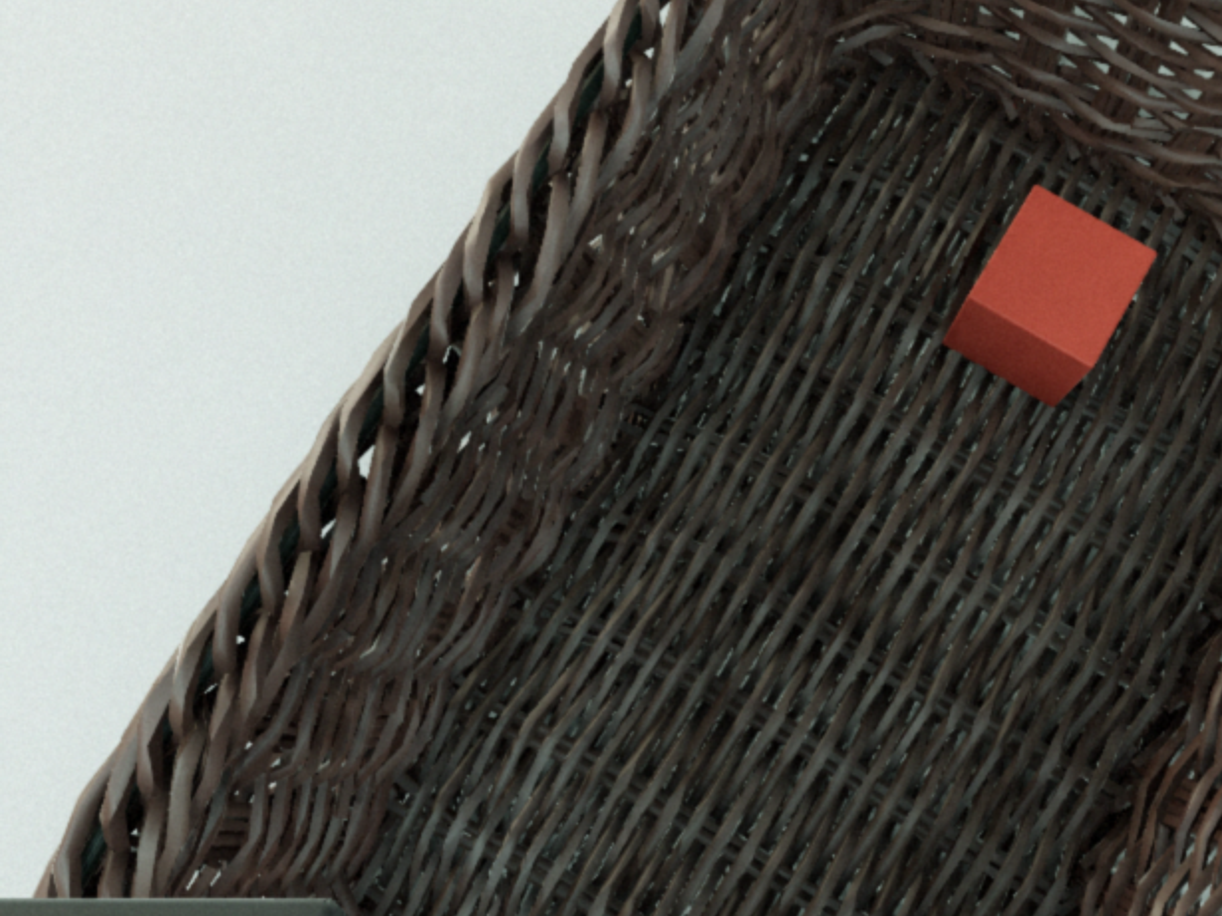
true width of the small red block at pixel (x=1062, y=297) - 3 cm
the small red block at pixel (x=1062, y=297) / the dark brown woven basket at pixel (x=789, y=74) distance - 8 cm
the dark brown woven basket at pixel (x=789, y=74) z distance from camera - 27 cm
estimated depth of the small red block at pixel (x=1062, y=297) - 25 cm
